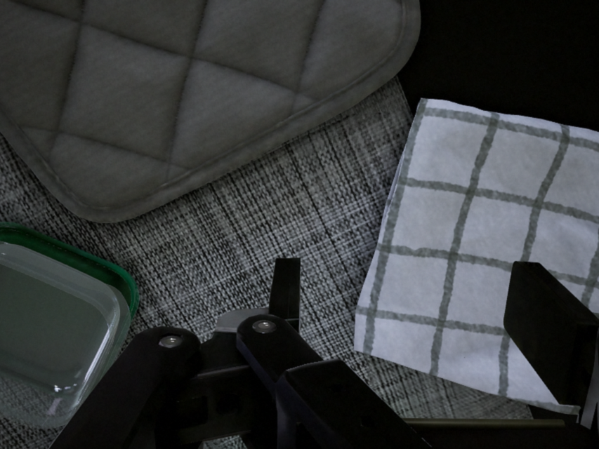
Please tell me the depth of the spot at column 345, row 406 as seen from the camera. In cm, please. That's 8.7 centimetres.
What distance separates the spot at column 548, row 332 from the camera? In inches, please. It's 5.5 inches away.
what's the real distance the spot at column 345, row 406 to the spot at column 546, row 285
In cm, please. Estimated: 8.1 centimetres.
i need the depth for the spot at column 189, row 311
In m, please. Its depth is about 0.322 metres.
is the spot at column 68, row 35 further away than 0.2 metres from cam yes
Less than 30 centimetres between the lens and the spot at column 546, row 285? yes
